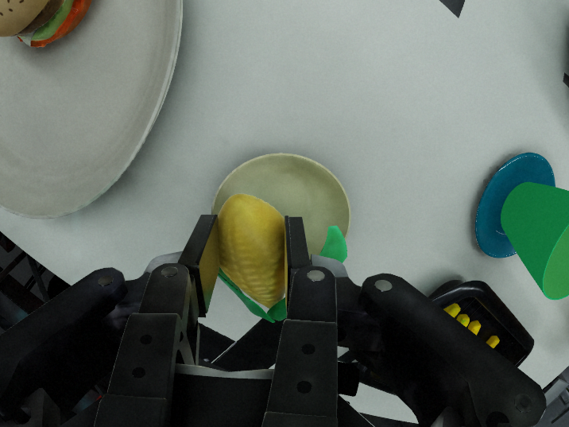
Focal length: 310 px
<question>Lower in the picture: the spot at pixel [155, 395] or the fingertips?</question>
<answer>the spot at pixel [155, 395]</answer>
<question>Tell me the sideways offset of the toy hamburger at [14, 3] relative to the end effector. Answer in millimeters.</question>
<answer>130 mm left</answer>
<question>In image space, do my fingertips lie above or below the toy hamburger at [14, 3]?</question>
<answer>below</answer>
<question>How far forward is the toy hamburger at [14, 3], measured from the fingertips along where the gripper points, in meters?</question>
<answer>0.019 m</answer>
